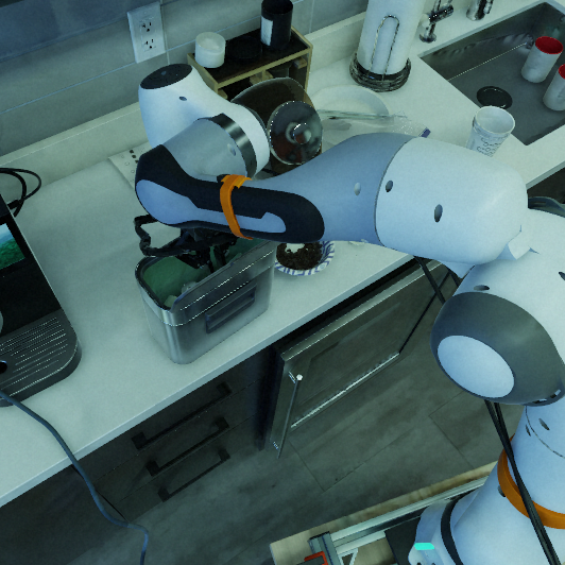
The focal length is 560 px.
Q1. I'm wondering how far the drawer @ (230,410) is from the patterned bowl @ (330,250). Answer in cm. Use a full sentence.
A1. The patterned bowl @ (330,250) and the drawer @ (230,410) sit about 47.5 cm from each other.

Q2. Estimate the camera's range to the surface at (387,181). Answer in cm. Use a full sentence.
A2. Looking through the camera, the surface at (387,181) is about 50.8 cm away.

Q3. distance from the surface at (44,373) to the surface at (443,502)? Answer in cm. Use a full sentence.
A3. The direct distance between the surface at (44,373) and the surface at (443,502) works out to 74.5 cm.

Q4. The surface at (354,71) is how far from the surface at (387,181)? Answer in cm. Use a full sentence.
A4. The straight-line distance between the surface at (387,181) and the surface at (354,71) is 111.9 cm.

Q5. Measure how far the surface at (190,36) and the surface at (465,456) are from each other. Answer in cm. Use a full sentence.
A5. From the surface at (190,36) to the surface at (465,456) it is 152.8 cm.

